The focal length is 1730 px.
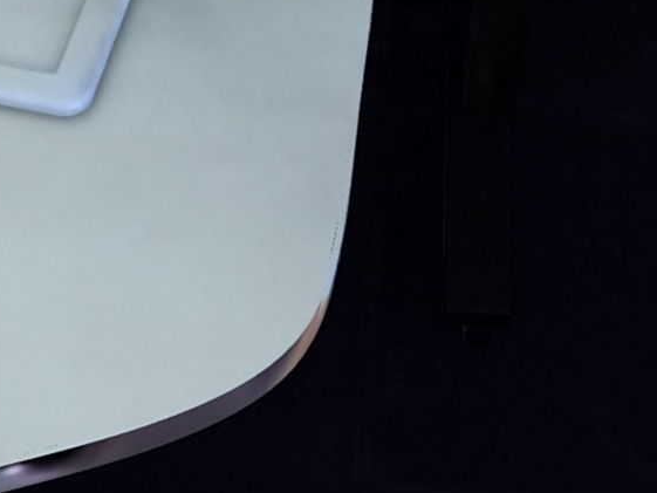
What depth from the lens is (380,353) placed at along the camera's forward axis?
186.7 cm

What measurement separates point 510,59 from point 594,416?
1.288 ft

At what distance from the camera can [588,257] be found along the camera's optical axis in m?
1.955

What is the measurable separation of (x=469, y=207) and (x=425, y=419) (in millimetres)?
235

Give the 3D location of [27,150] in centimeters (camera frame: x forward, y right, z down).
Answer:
(105.4, -18.3, -5.8)

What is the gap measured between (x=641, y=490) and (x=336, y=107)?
841 millimetres

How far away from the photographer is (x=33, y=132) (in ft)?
3.484

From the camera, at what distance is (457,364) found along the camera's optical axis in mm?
1864

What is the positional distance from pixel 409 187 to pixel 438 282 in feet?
0.440

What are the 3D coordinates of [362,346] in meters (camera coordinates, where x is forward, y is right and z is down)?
(1.871, 0.037, 0.107)

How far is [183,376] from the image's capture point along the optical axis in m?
0.969

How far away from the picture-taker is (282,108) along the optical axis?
108.4 centimetres

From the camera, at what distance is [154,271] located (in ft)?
3.307

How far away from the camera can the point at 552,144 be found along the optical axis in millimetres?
2047

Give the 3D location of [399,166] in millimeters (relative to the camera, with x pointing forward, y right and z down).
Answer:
(2015, 83, -93)

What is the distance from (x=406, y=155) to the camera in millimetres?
2026
